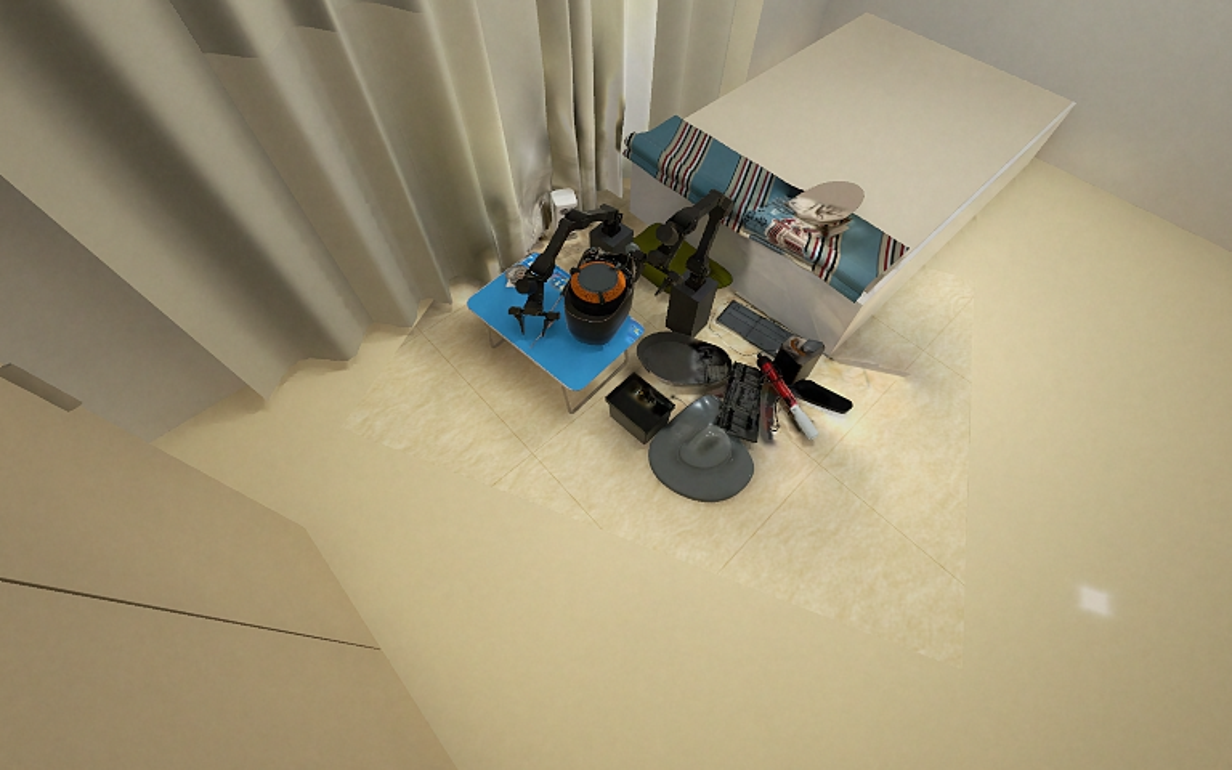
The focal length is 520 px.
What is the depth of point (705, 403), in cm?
213.1
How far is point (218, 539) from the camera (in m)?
1.181
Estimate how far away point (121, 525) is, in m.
0.892
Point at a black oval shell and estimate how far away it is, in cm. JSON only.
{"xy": [693, 366], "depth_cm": 226.2}
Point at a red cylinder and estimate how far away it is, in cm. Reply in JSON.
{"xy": [802, 419], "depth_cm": 206.1}
